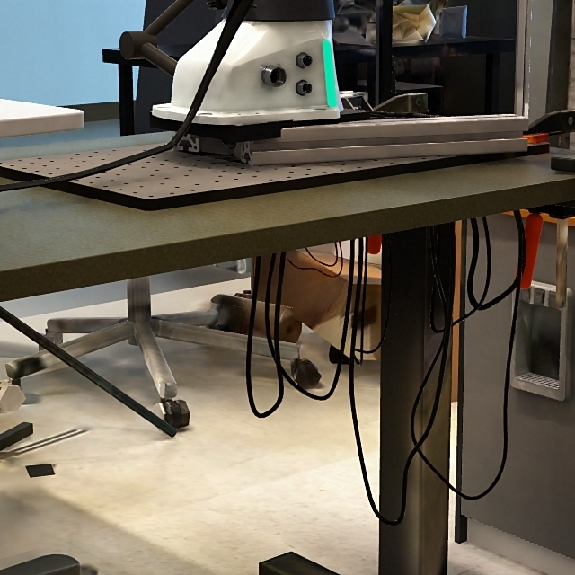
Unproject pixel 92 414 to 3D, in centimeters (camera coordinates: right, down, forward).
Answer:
(-40.4, 26.4, 302.8)

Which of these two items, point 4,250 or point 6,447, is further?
point 6,447

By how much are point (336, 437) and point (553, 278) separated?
34.05 inches

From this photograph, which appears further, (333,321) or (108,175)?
(333,321)

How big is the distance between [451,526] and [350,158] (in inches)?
39.62

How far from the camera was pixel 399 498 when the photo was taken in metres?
1.942

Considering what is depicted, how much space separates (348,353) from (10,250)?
6.619 ft

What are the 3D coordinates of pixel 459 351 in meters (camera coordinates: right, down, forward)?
(0.272, 0.102, 2.303)

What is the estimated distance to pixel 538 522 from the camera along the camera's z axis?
87.69 inches

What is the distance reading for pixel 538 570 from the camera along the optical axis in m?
2.272

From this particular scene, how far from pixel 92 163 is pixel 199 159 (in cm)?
12.1

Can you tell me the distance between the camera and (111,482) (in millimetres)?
2646

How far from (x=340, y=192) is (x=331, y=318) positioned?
1.790m

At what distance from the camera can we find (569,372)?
2127 mm

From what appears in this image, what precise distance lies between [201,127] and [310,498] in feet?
3.688

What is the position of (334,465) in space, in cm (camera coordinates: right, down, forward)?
(8.8, 33.4, 272.7)

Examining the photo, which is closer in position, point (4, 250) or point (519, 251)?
point (4, 250)

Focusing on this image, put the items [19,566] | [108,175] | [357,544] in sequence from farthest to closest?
[357,544]
[19,566]
[108,175]

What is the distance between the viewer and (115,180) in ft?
4.903

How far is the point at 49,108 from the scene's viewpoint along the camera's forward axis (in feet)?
6.926

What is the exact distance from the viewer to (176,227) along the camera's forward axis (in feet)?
4.303

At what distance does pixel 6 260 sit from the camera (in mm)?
1178

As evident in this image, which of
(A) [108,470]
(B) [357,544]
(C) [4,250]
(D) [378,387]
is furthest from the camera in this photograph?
(D) [378,387]
